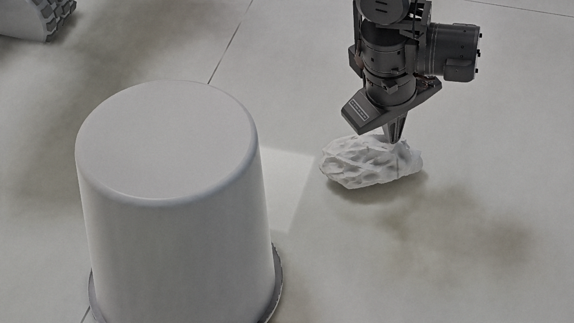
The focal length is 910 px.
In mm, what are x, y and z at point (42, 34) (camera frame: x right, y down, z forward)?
(-377, -196, 1410)

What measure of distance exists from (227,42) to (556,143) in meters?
0.516

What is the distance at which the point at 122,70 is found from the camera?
1374 millimetres

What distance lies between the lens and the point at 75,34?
1437mm

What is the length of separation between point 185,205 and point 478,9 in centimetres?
78.8

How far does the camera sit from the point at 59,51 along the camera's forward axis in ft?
4.618

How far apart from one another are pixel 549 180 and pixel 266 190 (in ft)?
1.227

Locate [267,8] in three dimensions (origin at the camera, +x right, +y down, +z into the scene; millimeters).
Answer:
(-31, -249, 1483)

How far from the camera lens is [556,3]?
148.9 cm

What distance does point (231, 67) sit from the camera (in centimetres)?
137.8

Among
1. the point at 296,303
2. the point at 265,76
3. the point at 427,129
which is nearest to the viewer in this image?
the point at 296,303

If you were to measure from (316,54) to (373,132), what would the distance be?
0.258 meters

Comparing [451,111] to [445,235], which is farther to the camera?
[451,111]

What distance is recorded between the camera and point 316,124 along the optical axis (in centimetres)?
128.8

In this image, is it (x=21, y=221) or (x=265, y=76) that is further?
(x=265, y=76)

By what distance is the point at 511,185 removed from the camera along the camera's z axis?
1203 mm

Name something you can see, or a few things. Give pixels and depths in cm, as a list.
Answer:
- grey trash bin (200,250): 91.2 cm

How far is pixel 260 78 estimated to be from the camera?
4.461 feet
